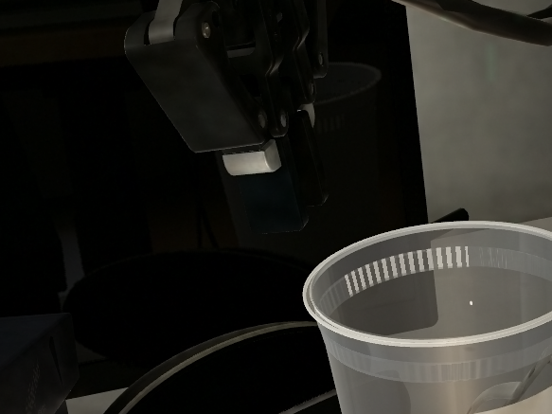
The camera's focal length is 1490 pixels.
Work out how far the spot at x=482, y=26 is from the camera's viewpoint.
Around 26.5cm.
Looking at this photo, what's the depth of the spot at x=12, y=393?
Around 52.9cm.
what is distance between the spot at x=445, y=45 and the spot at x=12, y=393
Around 55.5cm.
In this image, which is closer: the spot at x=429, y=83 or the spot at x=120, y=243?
The spot at x=120, y=243.
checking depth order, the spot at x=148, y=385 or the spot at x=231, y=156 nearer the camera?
The spot at x=231, y=156.
